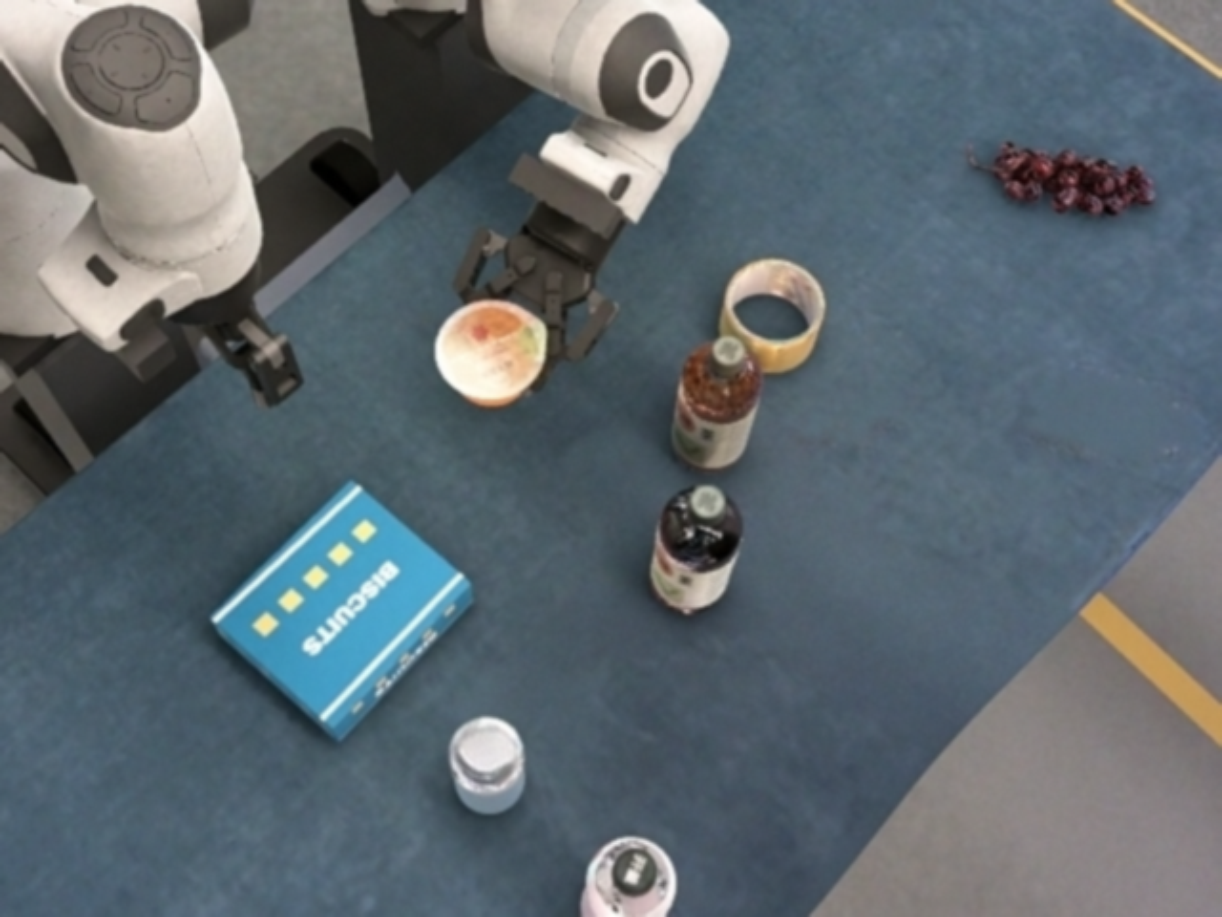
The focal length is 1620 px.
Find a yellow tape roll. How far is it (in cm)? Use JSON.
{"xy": [806, 295], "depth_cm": 147.4}
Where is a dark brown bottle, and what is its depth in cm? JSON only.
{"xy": [676, 568], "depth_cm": 128.6}
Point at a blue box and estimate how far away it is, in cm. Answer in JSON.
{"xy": [348, 646], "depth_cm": 131.0}
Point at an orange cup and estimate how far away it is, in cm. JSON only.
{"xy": [495, 354], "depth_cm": 133.2}
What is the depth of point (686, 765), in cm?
133.4
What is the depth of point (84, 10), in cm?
84.1
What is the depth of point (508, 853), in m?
1.301
